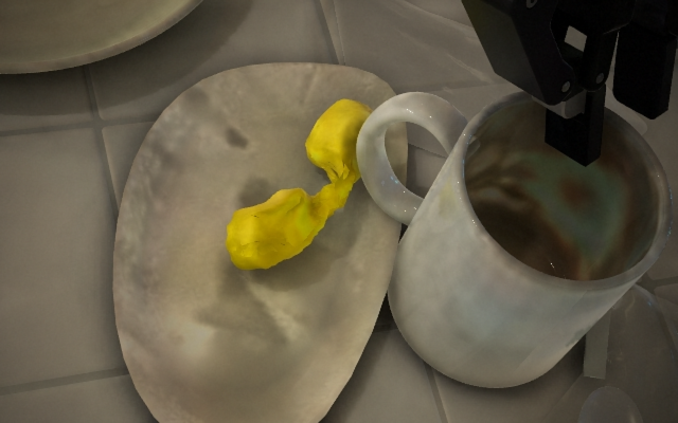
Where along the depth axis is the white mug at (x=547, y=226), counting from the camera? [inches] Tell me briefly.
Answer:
Somewhere near 22 inches.
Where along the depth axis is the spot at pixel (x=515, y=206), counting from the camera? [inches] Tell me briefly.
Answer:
Somewhere near 22 inches.
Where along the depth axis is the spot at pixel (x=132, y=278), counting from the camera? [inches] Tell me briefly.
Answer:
Somewhere near 20 inches.
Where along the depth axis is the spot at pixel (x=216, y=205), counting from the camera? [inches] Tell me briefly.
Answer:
Somewhere near 22 inches.
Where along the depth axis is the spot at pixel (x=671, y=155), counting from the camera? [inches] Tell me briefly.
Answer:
Somewhere near 24 inches.
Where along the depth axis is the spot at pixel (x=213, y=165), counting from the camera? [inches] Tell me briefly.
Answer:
Somewhere near 22 inches.
